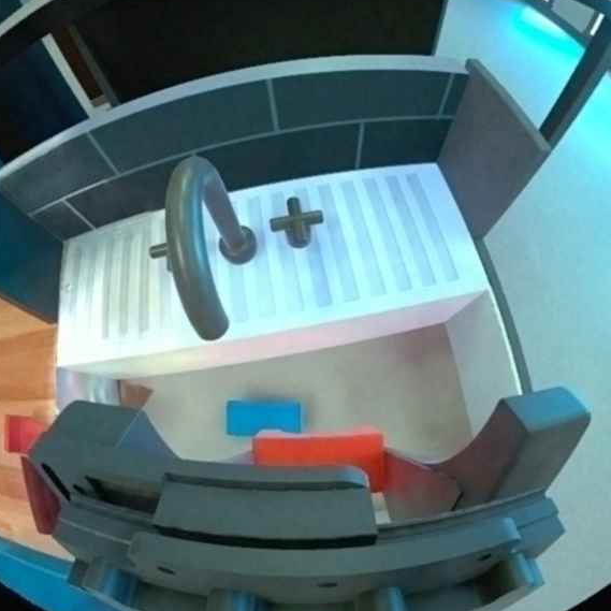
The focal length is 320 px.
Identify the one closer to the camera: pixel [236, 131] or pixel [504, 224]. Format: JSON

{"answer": "pixel [236, 131]"}

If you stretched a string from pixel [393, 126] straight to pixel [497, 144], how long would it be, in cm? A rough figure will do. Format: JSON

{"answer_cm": 7}

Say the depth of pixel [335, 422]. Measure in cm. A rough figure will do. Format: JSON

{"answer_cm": 27}

